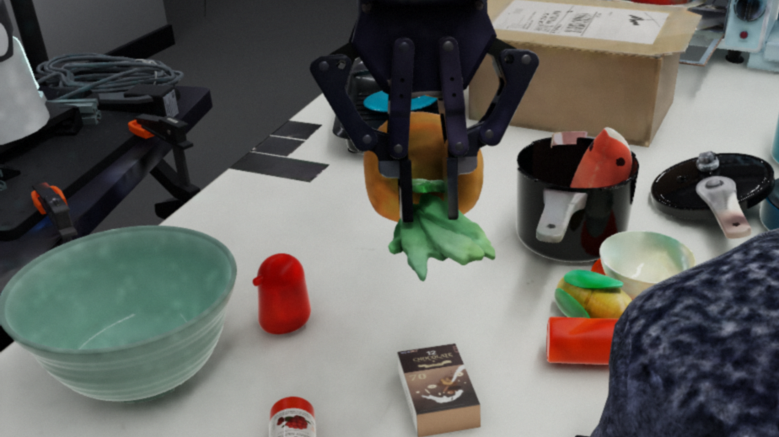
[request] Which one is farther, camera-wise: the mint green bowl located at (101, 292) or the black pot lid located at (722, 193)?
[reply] the black pot lid
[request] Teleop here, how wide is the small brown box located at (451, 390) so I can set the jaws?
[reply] about 1.9 inches
